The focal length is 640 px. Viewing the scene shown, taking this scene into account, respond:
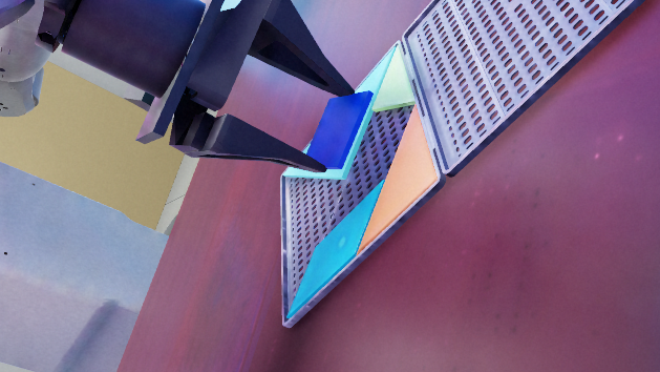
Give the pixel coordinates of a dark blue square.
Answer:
(333, 145)

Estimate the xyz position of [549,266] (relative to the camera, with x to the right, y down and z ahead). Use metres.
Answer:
(0.086, 0.032, 0.252)

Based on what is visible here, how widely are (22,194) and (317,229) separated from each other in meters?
0.55

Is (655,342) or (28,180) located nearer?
(655,342)

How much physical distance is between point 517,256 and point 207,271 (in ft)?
1.18

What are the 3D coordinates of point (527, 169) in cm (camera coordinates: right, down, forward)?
(8.8, -0.7, 28.5)

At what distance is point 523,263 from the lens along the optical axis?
264 mm

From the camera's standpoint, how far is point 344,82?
37.8 centimetres

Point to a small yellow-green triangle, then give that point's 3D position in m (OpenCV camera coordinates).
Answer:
(396, 84), at (0.042, -0.065, 0.411)

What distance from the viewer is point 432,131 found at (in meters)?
0.35

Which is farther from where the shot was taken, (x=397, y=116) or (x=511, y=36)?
(x=397, y=116)

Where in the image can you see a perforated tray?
(431, 107)

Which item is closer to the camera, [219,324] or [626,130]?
[626,130]

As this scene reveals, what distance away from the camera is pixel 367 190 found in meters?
0.39

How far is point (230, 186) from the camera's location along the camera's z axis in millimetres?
617

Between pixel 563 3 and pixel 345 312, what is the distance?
196 millimetres

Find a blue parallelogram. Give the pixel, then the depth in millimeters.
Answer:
(346, 236), 381 millimeters

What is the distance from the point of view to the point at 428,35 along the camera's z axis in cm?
41.1

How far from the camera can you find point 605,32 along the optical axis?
27.7 cm

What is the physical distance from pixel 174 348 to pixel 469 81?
35.5cm

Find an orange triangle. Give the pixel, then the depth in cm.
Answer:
(406, 169), 35.8 cm

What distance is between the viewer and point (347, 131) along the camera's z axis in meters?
0.37
